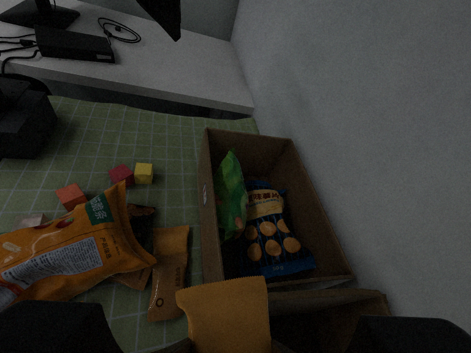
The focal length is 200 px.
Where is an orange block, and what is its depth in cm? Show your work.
Location: (67, 197)
Edge pixels: (65, 186), (76, 204)
Apparent size = √((76 − 65)² + (204 − 186)²) = 21 px
Real size ≈ 4.0 cm
Depth = focal length × real size ÷ apparent size = 200 × 4.0 ÷ 21 = 38.1 cm
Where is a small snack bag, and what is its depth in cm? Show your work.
Location: (172, 235)
Edge pixels: (153, 246), (187, 246)
Apparent size = 187 − 153 = 34 px
Real size ≈ 6.3 cm
Depth = focal length × real size ÷ apparent size = 200 × 6.3 ÷ 34 = 37.1 cm
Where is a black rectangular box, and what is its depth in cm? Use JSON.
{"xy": [86, 46], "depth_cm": 64.2}
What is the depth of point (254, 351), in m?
0.122
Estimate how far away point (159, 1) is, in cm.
28.8
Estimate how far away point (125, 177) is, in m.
0.430
